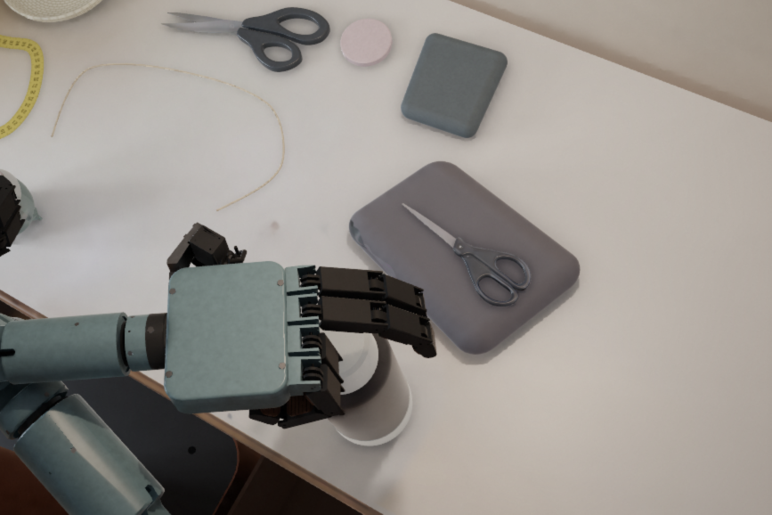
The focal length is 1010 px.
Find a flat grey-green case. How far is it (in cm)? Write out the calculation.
Position in the image: (442, 97)
Endpoints: (437, 129), (469, 42)
Apparent size = √((469 − 437)² + (129 − 42)²) = 93 px
Real size ≈ 11.8 cm
Depth = focal length × real size / apparent size = 1010 × 11.8 / 93 = 128.2 cm
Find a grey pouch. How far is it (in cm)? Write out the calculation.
Position in the image: (555, 269)
Endpoints: (399, 182), (531, 317)
Apparent size = √((531 − 399)² + (317 − 182)²) = 189 px
Real size ≈ 21.3 cm
Depth = focal length × real size / apparent size = 1010 × 21.3 / 189 = 113.8 cm
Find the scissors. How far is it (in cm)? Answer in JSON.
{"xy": [485, 258], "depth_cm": 109.1}
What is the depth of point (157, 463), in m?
1.589
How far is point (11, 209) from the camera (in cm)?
105.4
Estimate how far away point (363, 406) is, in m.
0.928
